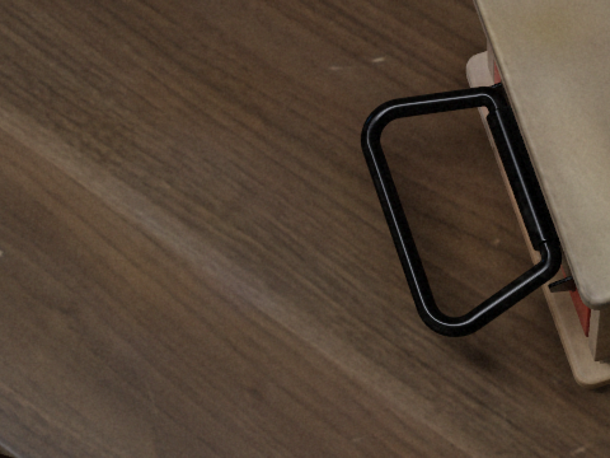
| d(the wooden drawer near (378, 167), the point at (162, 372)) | 12.3 centimetres. |
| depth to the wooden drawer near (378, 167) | 113.8 centimetres. |
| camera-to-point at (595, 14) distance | 108.5 centimetres. |
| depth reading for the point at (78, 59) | 121.5 centimetres. |
